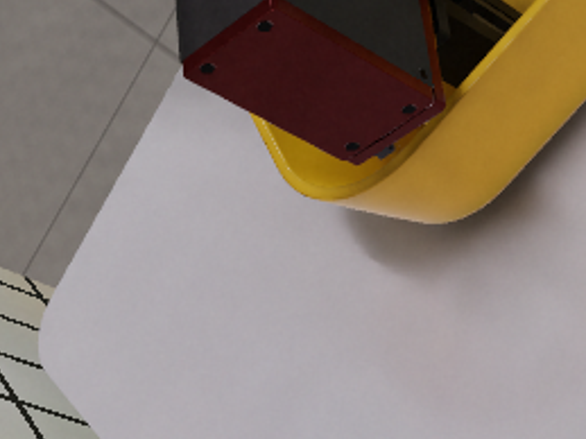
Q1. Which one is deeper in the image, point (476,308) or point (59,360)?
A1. point (59,360)

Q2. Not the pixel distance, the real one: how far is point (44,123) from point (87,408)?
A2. 1.627 meters

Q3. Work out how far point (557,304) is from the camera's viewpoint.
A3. 0.633 meters

